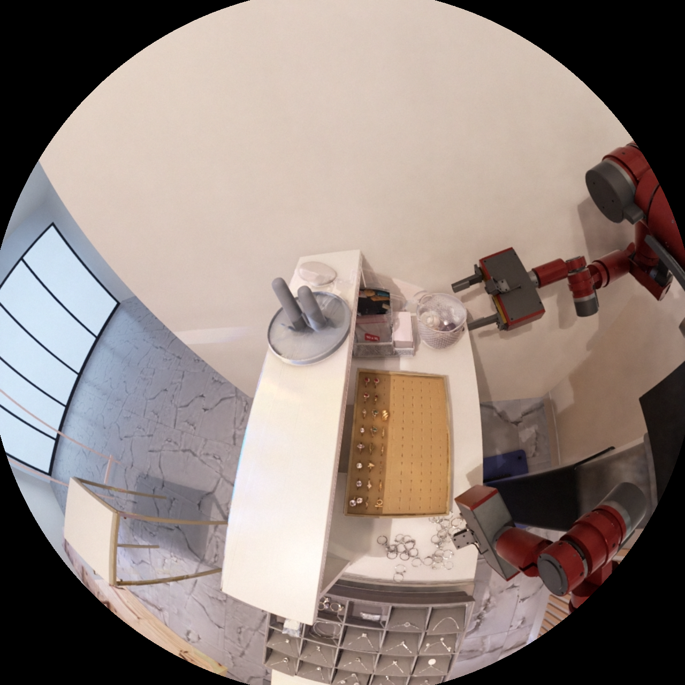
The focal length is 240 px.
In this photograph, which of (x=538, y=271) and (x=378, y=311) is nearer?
(x=538, y=271)

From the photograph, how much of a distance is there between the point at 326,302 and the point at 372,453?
0.29 metres

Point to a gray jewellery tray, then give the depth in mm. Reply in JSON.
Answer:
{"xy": [368, 606], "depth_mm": 251}

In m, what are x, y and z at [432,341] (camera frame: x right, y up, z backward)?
(0.211, 0.002, -0.550)

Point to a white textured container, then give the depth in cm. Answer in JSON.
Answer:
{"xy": [438, 305], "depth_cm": 58.7}

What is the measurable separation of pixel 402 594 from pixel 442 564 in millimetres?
97

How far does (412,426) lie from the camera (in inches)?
17.67

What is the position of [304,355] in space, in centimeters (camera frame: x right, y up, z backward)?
(-5.8, -2.0, -37.1)

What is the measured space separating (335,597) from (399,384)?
0.45 m

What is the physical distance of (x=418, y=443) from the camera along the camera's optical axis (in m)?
0.43

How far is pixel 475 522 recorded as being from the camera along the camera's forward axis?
0.23 m

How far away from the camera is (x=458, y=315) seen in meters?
0.56

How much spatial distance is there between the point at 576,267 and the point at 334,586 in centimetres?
77.7

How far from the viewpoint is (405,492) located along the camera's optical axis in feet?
1.24

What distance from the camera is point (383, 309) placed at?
581mm

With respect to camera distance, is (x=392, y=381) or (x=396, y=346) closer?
(x=392, y=381)

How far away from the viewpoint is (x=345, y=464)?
0.43 m

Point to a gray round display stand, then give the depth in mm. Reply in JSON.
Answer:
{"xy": [317, 319], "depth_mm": 377}

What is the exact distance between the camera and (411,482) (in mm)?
387
